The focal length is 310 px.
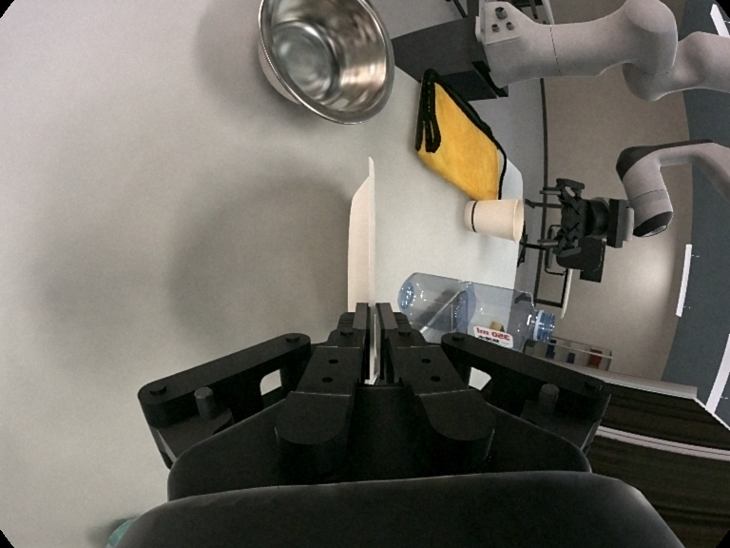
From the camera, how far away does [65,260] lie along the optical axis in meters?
0.115

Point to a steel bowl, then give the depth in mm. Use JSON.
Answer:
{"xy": [302, 48], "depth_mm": 207}

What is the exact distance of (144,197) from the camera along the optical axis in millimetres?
148

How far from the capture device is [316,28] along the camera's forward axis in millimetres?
208

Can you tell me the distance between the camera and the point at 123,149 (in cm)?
13.1

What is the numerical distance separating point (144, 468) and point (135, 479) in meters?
0.013

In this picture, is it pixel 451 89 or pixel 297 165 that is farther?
pixel 451 89

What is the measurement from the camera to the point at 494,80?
1.611 ft

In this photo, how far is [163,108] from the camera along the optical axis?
144mm

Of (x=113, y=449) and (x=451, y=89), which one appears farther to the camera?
(x=451, y=89)

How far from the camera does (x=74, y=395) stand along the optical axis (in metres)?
0.120

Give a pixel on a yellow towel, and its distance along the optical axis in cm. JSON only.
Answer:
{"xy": [474, 166], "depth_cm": 45.8}

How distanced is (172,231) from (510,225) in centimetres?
43.3

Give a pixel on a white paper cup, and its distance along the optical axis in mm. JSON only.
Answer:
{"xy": [485, 221], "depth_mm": 456}

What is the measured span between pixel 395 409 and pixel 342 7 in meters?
0.286

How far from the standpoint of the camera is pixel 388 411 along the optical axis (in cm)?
6.3

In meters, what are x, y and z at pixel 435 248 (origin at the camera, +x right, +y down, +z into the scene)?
(0.099, -0.035, 0.422)

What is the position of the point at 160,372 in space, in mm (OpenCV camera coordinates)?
(-139, 67, 169)

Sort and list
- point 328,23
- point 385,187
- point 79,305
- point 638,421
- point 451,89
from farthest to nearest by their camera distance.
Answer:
point 638,421 > point 451,89 > point 385,187 > point 328,23 > point 79,305

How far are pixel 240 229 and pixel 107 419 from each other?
0.550 feet
